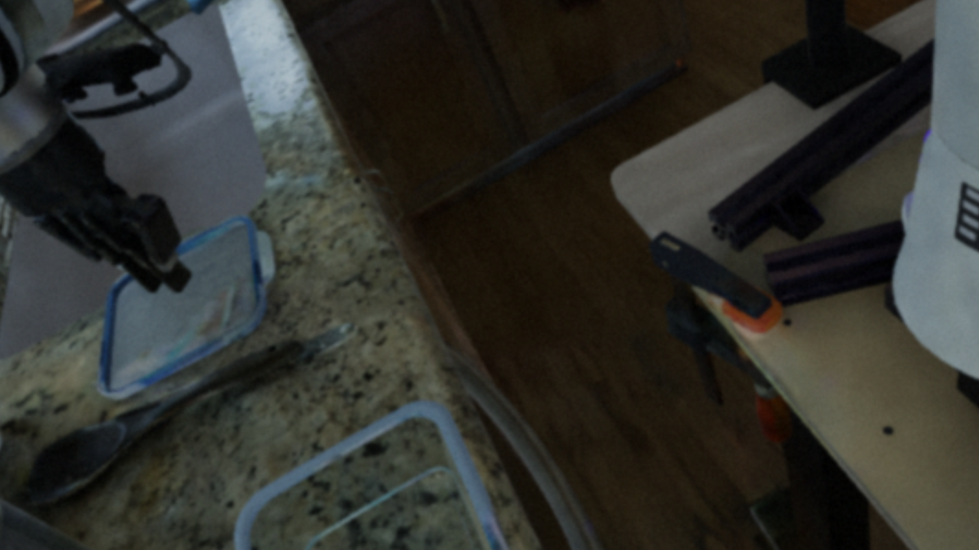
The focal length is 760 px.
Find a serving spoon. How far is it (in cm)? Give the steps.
Pixel: (45, 486)
Edge pixels: (27, 488), (263, 347)
Span in the image = √((263 - 27)² + (488 - 347)²) = 275 px
Real span ≈ 22.7 cm
Depth = focal length × real span / span in the image = 760 × 22.7 / 275 = 62.7 cm
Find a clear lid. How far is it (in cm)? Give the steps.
Pixel: (208, 304)
Edge pixels: (101, 346), (274, 257)
Span in the image = √((274 - 101)² + (346 - 257)²) = 195 px
Real span ≈ 18.8 cm
Depth = focal length × real span / span in the image = 760 × 18.8 / 195 = 73.3 cm
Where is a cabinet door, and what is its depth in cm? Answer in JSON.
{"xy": [543, 89], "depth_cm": 194.2}
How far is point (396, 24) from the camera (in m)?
1.70
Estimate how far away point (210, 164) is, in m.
1.42
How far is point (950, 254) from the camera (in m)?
0.39
